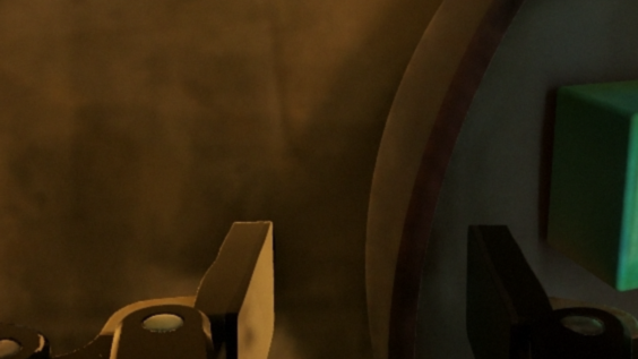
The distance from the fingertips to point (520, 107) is 0.052 meters.
